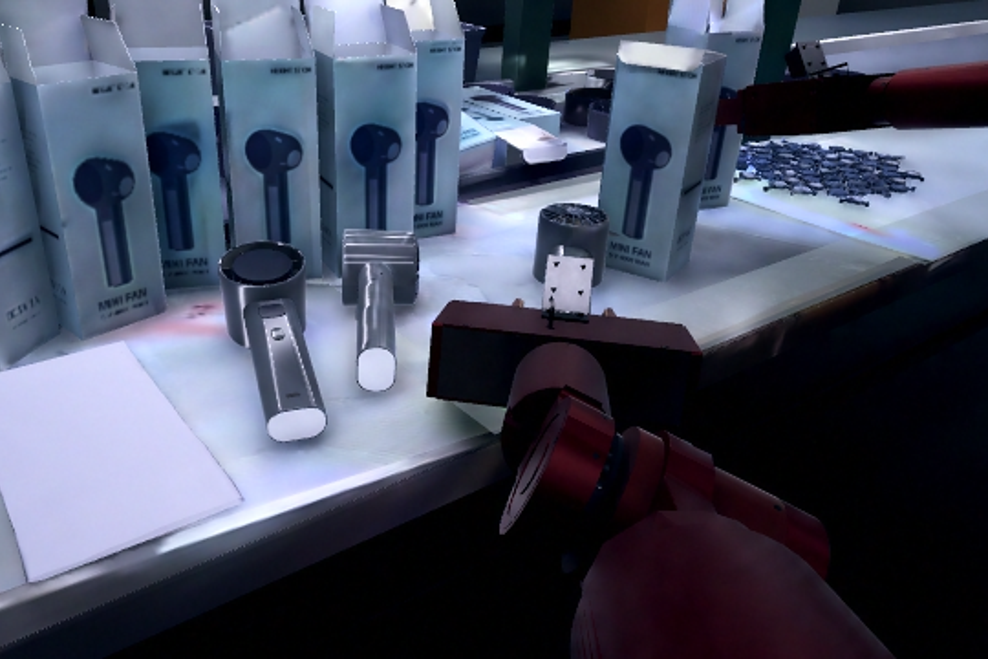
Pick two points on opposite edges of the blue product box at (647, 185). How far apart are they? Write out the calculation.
Actual span ≈ 18.9 cm
Edge pixels: (631, 274), (674, 46)
Apparent span = √((674 − 631)² + (274 − 46)²) = 232 px
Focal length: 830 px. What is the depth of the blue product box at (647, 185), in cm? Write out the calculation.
Depth = focal length × actual span / apparent span = 830 × 18.9 / 232 = 67.6 cm
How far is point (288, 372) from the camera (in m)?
0.503
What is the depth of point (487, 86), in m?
1.302
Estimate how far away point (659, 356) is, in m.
0.432
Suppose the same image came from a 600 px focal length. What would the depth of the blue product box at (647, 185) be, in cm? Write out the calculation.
Depth = focal length × actual span / apparent span = 600 × 18.9 / 232 = 48.9 cm
